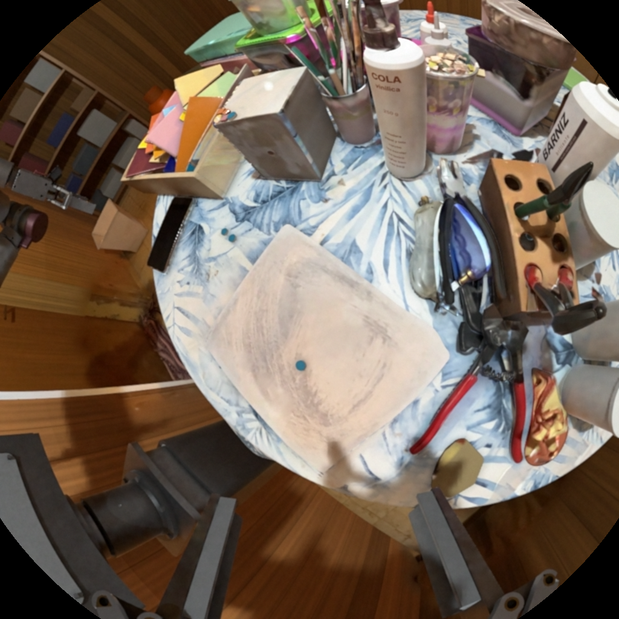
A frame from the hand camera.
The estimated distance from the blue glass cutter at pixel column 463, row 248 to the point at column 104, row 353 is 1514 millimeters.
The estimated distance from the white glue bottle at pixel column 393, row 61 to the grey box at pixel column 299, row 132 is 153 millimeters.
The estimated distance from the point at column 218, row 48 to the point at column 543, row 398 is 838 millimeters.
